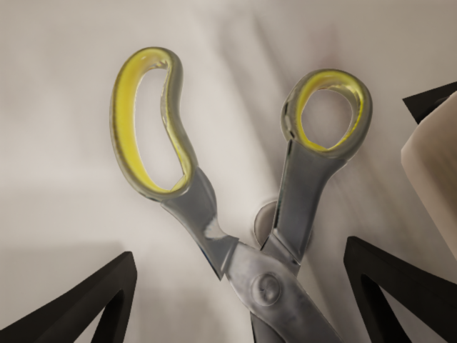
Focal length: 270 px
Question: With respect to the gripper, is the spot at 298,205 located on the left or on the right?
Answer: right

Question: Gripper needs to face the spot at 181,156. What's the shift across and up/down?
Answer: 3 cm left, 3 cm up

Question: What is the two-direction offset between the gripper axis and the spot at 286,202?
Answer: 2 cm right, 2 cm up

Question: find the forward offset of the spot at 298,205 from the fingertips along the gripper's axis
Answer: around 1 cm

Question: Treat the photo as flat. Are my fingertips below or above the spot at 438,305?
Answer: above

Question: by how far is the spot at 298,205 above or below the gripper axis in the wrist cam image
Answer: 2 cm up

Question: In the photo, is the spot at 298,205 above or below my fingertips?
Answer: above

